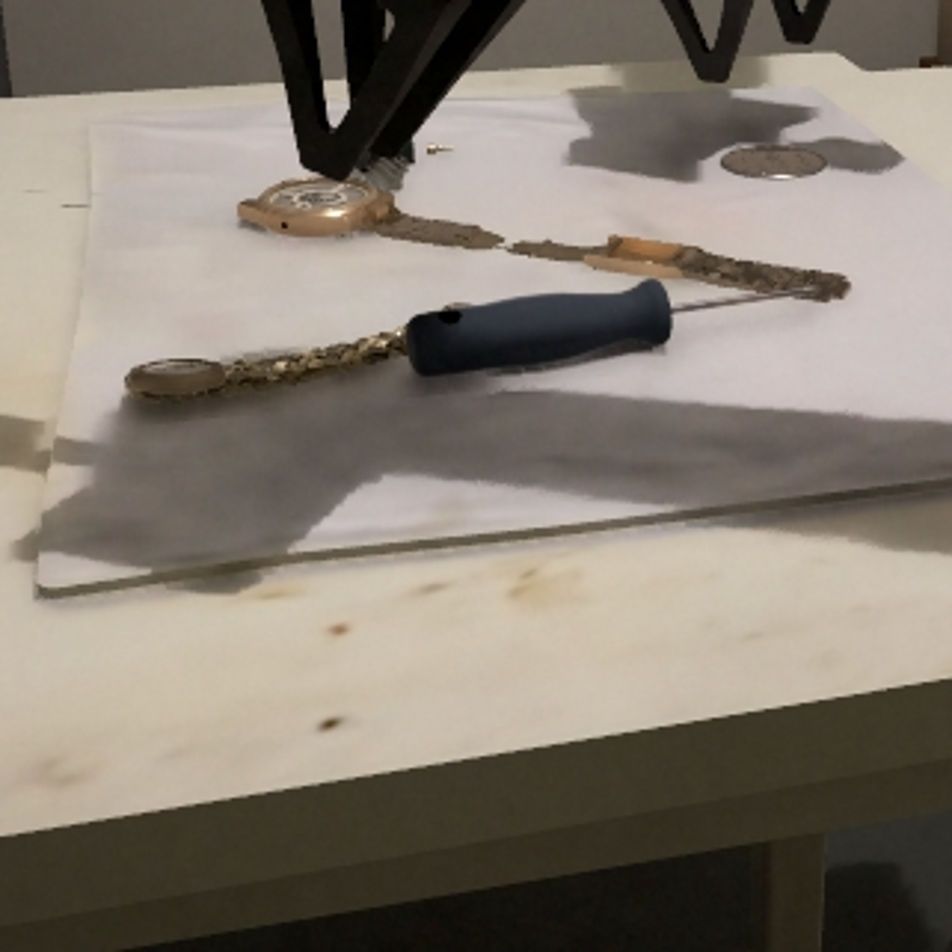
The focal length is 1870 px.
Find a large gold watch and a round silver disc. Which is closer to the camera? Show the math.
Large gold watch: pixel (342, 215), depth: about 81.9 cm
Round silver disc: pixel (760, 164), depth: about 90.7 cm
Comparison: 81.9 < 90.7
Closer to the camera: large gold watch
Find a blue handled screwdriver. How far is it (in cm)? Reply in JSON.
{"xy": [446, 339], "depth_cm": 66.1}
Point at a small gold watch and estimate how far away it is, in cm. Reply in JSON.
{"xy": [372, 348], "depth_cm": 67.8}
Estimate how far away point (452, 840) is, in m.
0.468
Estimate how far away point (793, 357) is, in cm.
68.7
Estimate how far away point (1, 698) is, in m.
0.490
